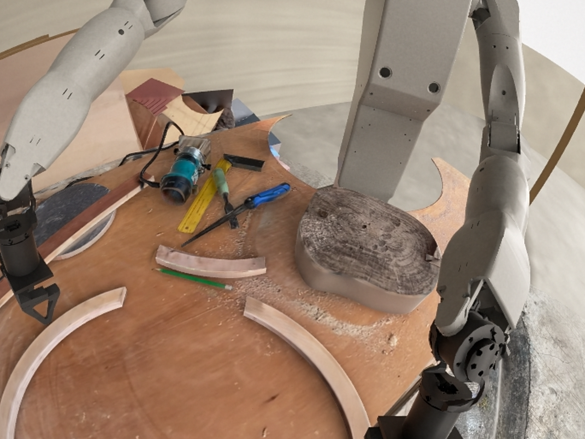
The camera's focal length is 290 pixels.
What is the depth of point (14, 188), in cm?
24.6
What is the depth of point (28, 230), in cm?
29.9
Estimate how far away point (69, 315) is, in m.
0.43
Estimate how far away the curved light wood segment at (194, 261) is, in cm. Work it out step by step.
Real size: about 21.3 cm
Opposite edges: (155, 257), (265, 270)
Size in the image = sqrt((265 - 155)^2 + (270 - 257)^2) = 111 px
Depth = focal length * real size / size in the image = 290 * 21.3 / 111 = 55.6 cm
